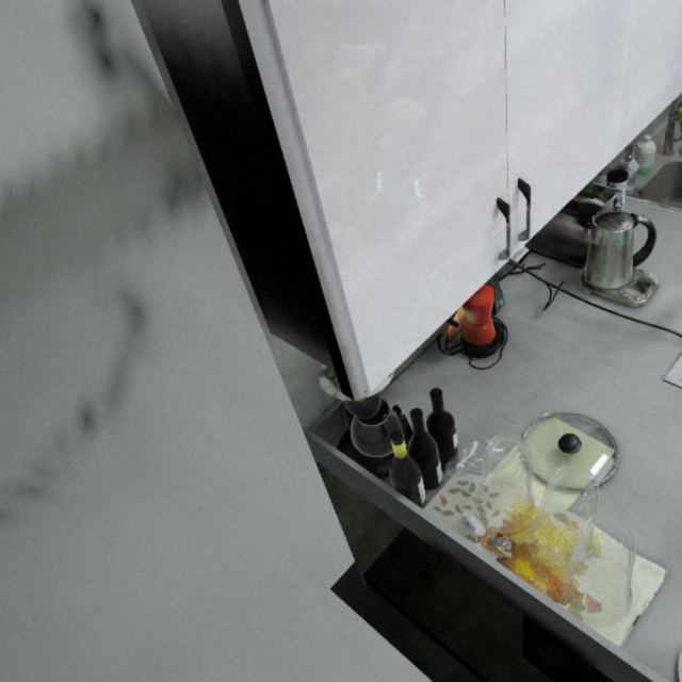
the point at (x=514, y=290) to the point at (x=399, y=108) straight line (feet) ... 4
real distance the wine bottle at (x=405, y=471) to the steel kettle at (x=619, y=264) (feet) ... 3
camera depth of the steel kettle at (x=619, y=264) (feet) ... 6
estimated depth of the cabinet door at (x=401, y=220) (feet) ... 4
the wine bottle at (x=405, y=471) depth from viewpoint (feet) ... 5
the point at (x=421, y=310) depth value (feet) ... 4
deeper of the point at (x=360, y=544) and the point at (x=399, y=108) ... point at (x=360, y=544)
